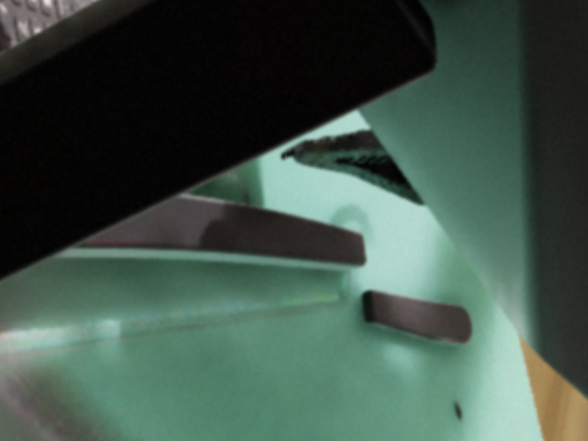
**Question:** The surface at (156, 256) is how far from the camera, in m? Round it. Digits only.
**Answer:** 0.60

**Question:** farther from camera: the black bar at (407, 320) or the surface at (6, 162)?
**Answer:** black bar at (407, 320)

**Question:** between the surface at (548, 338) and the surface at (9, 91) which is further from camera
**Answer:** surface at (548, 338)

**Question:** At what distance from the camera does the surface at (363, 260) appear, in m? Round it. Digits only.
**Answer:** 0.71

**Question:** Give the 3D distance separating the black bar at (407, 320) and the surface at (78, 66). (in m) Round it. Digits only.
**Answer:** 0.33

